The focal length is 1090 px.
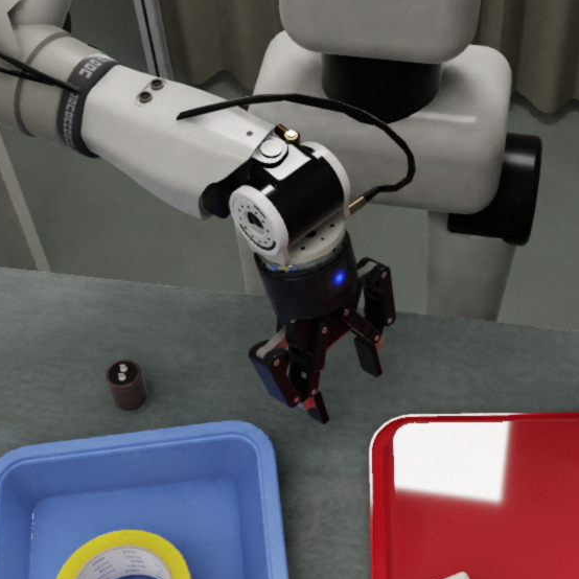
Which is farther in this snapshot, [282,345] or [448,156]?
[448,156]

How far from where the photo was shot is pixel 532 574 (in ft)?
2.84

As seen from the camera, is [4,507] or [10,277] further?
[10,277]

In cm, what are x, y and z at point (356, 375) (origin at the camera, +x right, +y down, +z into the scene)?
(6.4, 8.2, 103.8)

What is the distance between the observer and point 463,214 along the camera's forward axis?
46.33 inches

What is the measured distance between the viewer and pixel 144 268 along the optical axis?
2.17 metres

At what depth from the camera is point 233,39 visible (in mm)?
2368

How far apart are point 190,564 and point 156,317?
0.920ft

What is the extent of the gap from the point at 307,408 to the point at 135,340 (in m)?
0.25

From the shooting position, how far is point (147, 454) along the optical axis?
96.5 centimetres

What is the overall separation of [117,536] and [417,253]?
1344 mm

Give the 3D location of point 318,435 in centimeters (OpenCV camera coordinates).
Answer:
(2.6, 13.4, 99.7)

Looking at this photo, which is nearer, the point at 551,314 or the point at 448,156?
the point at 448,156

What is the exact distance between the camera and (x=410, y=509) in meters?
0.91

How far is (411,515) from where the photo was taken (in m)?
0.91

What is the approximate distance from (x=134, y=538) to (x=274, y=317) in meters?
0.29

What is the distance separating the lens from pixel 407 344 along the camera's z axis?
1.06 meters
